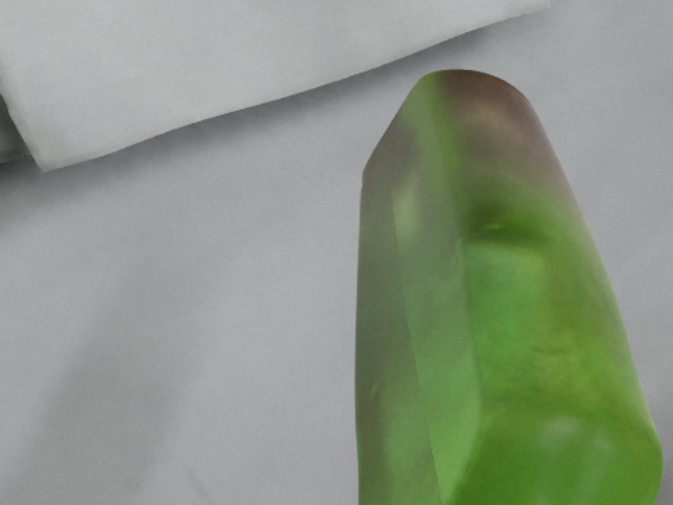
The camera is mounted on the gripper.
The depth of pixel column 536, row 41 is 33.8 cm.
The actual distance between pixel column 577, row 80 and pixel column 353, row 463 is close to 11.3 cm.
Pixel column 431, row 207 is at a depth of 19.5 cm.
